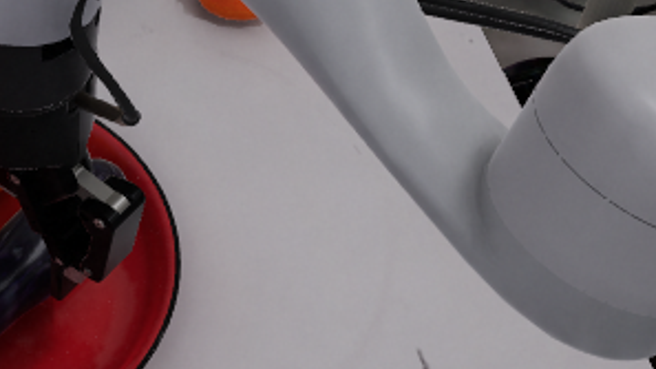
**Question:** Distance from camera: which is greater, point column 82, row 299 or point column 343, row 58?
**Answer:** Point column 82, row 299.

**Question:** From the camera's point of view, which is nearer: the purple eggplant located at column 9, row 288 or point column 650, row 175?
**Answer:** Point column 650, row 175.

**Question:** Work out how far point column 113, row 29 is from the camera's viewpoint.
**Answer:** 135 cm.

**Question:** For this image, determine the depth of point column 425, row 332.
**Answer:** 124 cm.

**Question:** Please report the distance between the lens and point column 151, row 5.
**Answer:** 136 cm.

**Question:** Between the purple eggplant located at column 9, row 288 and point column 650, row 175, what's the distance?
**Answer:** 53 cm.

